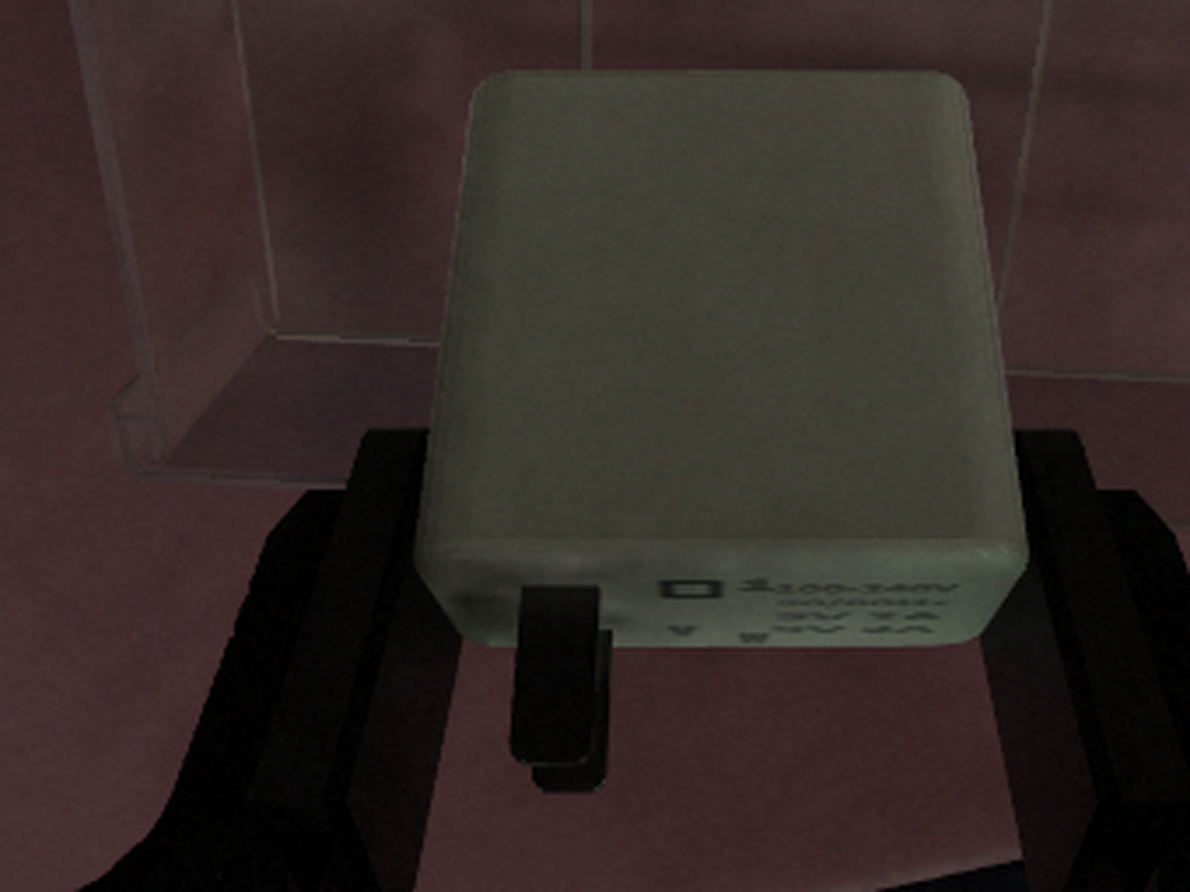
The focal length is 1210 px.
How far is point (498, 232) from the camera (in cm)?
10.7
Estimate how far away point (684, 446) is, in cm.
9.7
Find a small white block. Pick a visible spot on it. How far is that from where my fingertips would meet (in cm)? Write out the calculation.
Where the fingertips would meet: at (722, 526), depth ≈ 11.1 cm
Small white block: at (712, 397), depth ≈ 9.9 cm
Forward = object depth - fingertip depth = 9.9 - 11.1 = -1.2 cm
Right of the fingertips ≈ -0.1 cm
Down from the fingertips ≈ -1.3 cm
Distance = sqrt(forward^2 + right^2 + down^2) = sqrt((-1.2)^2 + (-0.1)^2 + (-1.3)^2) = 1.8 cm
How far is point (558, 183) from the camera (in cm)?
11.0
